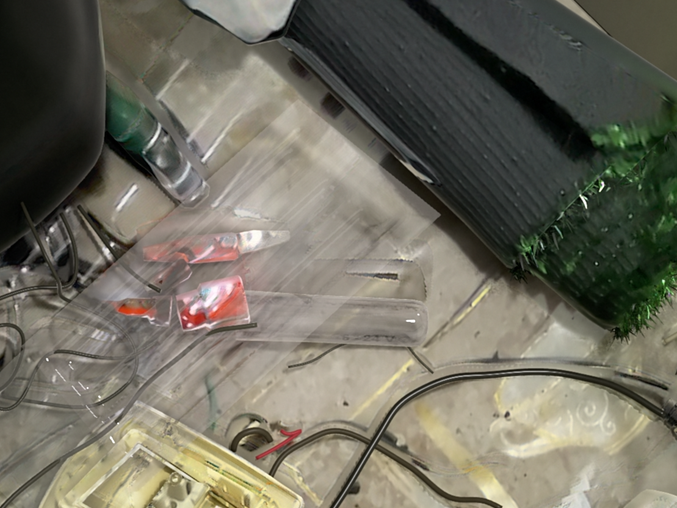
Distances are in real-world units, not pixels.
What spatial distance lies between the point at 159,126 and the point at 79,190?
0.052 metres

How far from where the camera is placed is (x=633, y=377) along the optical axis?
3.547ft

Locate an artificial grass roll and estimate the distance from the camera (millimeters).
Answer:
(529, 174), 1024 millimeters

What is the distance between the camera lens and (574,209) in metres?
1.019

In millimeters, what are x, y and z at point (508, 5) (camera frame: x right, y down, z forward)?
(81, -119, 1034)

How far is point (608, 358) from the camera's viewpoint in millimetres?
1083

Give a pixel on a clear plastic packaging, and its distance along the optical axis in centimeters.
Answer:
(259,220), 105.7 centimeters

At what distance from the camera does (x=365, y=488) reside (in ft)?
3.491

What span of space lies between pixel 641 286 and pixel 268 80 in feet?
0.736

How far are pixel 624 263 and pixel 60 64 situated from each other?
11.11 inches

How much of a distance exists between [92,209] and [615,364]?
0.903 ft

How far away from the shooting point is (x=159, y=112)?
3.620ft

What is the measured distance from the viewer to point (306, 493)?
1.062 meters

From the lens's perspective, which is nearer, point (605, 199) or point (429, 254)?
point (605, 199)

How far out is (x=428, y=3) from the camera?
1.031 m

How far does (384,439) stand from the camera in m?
1.070

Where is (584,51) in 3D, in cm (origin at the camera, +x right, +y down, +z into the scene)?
(11.8, -9.7, 103.1)

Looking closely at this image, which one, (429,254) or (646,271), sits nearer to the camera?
(646,271)
